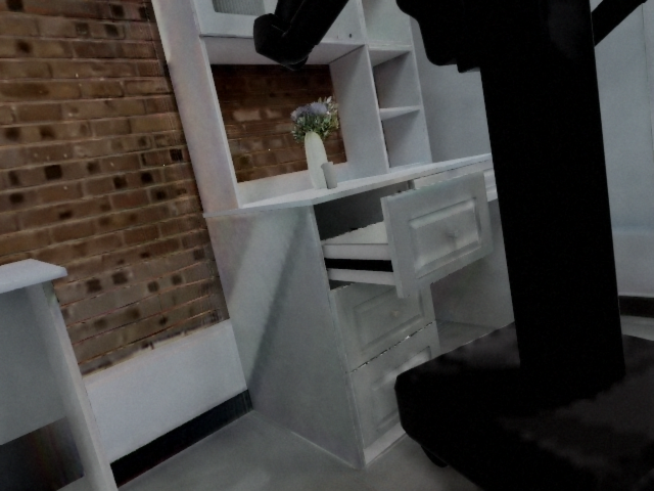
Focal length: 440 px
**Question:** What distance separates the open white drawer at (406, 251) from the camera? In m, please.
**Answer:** Somewhere near 0.95 m.

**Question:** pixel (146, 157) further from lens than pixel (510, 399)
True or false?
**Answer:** true

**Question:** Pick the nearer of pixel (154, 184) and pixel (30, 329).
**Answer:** Pixel (30, 329) sits closer.

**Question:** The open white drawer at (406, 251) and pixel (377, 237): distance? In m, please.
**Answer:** That's roughly 0.39 m.

